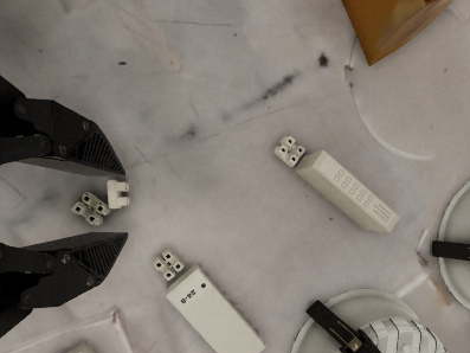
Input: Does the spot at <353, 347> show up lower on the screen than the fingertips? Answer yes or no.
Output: Yes.
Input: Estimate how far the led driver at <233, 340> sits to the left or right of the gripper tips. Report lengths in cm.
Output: Right 8.6 centimeters.
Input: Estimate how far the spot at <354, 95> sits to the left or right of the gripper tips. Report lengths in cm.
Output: Right 20.5 centimeters.
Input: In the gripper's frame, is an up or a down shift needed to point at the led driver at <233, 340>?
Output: Down.
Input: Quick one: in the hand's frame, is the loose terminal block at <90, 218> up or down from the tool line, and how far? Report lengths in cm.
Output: Down 1.1 centimeters.
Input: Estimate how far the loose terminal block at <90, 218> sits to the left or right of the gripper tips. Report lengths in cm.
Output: Left 2.7 centimeters.
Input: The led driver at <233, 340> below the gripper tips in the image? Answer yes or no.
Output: Yes.
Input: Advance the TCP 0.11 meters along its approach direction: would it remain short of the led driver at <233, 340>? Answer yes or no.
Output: No.
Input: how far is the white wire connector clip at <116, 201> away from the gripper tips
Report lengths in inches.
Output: 1.0 inches.
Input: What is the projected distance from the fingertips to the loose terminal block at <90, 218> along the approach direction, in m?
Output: 0.025 meters.
